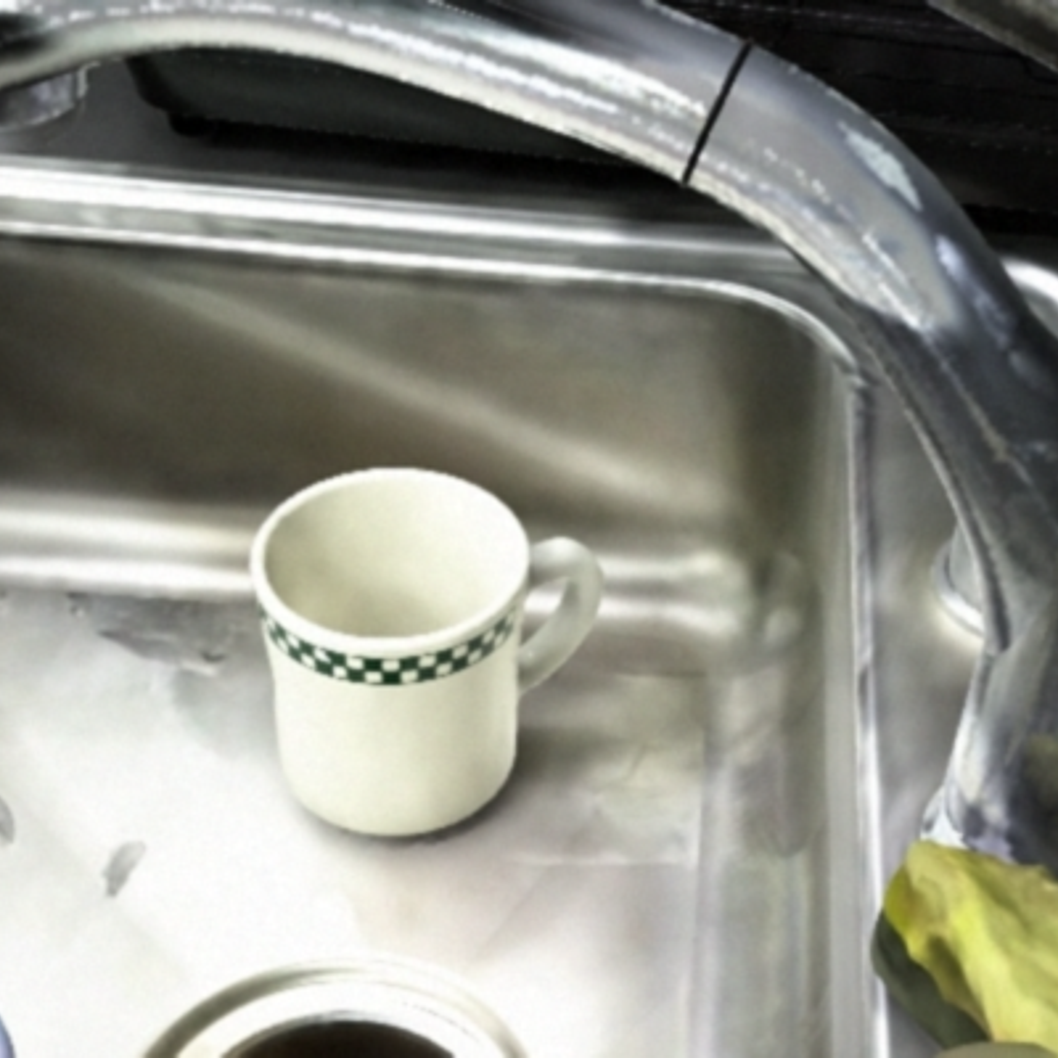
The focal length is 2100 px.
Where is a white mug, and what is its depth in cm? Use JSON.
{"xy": [361, 569], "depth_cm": 66.5}
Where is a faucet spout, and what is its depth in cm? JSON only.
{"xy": [490, 56], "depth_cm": 38.3}
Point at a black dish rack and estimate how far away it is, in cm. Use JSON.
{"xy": [794, 11], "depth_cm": 64.5}
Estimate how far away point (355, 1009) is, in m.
0.61
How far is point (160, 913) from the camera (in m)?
0.63
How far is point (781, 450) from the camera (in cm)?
69.7
